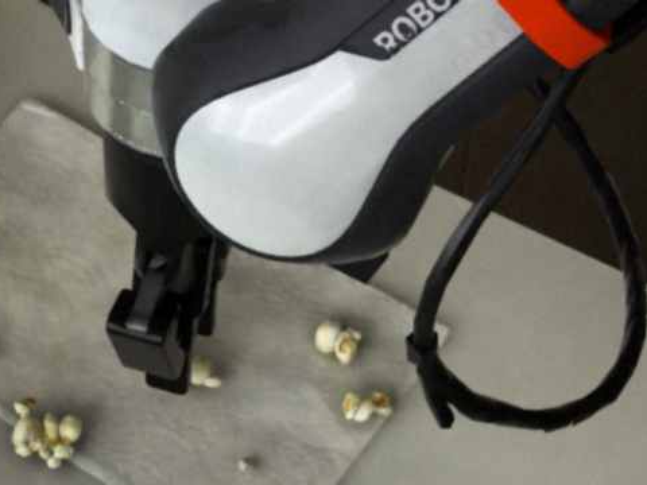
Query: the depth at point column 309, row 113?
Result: 0.520 m.
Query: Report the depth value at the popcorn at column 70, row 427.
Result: 0.825 m.
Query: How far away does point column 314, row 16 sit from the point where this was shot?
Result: 0.507 m.
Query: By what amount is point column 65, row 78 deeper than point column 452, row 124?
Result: 0.490 m.
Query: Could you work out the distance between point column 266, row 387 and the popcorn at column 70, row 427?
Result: 0.104 m.
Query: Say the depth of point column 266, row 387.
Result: 0.868 m.
